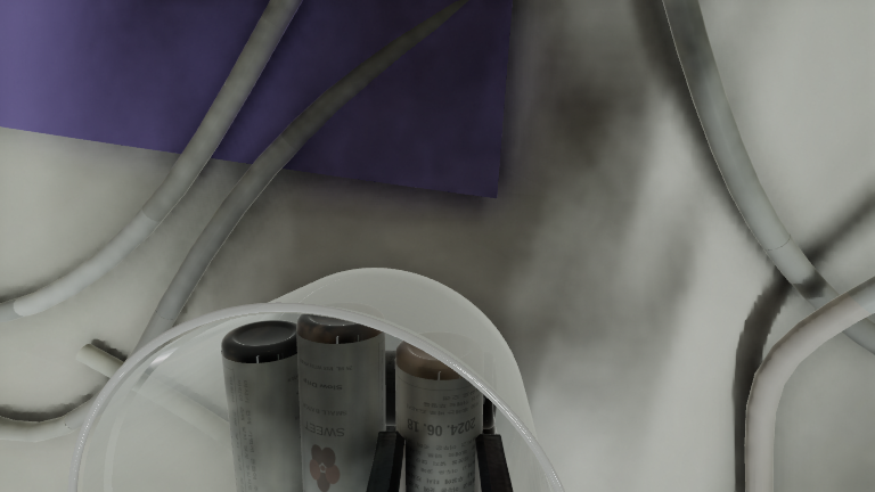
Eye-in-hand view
(1) how much distance between gripper fingers and the grey cable near (694, 59)
No need to be exact. Tell me briefly.
Solution: The grey cable near (694, 59) lies roughly 12 cm from the fingertips.
